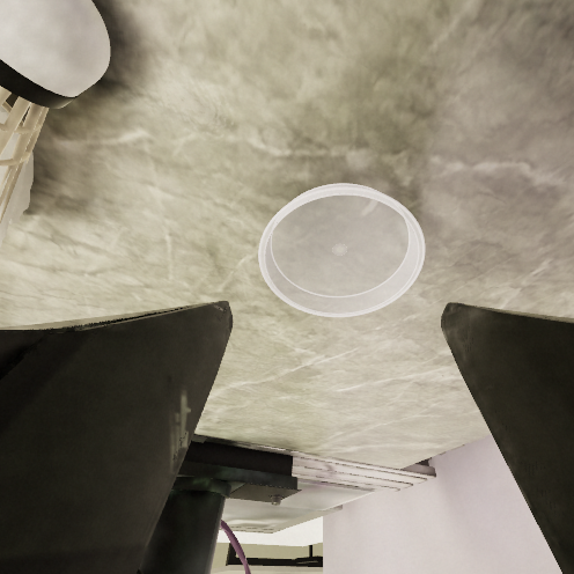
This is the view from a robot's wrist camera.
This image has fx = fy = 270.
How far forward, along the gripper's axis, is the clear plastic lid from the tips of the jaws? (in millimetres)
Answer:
About 25 mm
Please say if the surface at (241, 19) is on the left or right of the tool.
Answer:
Left
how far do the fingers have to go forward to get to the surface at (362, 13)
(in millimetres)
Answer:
About 25 mm
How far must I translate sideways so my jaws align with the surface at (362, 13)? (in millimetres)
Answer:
5 mm to the right
